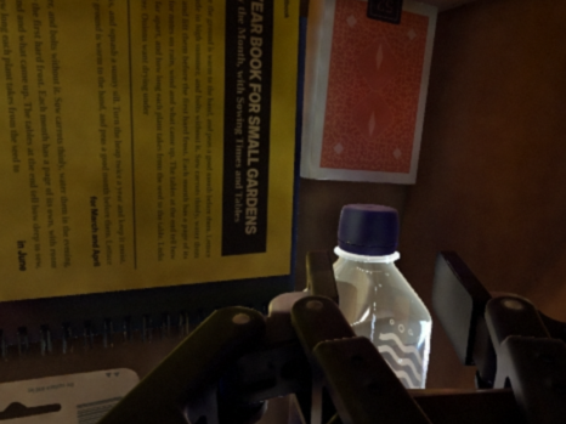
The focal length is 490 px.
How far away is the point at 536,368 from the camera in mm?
89

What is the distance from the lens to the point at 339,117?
0.804 ft

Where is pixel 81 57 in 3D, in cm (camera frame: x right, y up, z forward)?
(-7.0, 5.3, 17.7)

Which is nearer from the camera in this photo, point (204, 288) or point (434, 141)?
point (204, 288)

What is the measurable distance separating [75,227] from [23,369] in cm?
8.8

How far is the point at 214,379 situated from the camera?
10.0 centimetres

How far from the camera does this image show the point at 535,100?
8.18 inches

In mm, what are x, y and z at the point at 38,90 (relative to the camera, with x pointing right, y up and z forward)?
(-83, 41, 174)

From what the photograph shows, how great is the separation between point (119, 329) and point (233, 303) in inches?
2.16

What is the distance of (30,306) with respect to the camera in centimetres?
21.3

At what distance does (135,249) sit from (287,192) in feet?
0.220

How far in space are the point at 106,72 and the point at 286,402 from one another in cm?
20.1

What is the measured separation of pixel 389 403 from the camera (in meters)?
0.080

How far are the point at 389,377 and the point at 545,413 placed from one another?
0.085 feet

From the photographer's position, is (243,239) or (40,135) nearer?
(40,135)

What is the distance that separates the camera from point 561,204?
0.193m

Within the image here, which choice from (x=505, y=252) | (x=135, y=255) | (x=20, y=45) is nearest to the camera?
(x=20, y=45)

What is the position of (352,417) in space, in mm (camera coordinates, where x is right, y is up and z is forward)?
(12, -34, 79)

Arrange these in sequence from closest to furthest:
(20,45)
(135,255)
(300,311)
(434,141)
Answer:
(300,311) < (20,45) < (135,255) < (434,141)

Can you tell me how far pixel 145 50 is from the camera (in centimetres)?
18.4

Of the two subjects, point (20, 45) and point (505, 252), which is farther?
point (505, 252)

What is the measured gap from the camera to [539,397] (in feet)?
0.268

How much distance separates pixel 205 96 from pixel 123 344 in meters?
0.128
